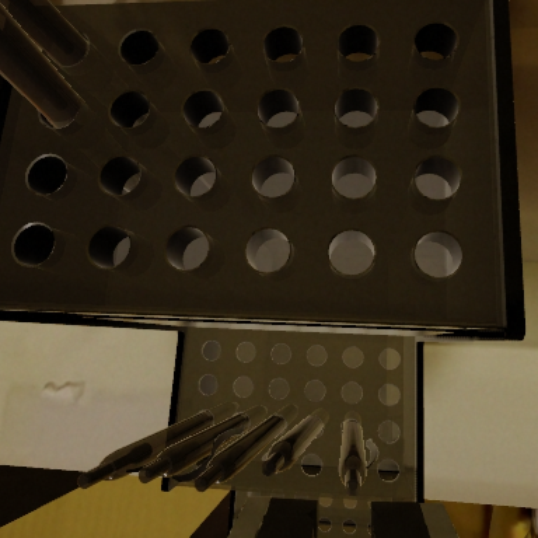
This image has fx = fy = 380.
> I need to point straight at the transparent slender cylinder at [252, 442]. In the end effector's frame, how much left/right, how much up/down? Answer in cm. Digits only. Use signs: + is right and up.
(-4.0, -1.3)
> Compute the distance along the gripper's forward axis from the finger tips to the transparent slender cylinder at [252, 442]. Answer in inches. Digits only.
3.2
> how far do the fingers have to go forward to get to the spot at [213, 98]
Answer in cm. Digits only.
1.7
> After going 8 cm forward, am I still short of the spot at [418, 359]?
yes
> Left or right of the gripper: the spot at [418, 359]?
right
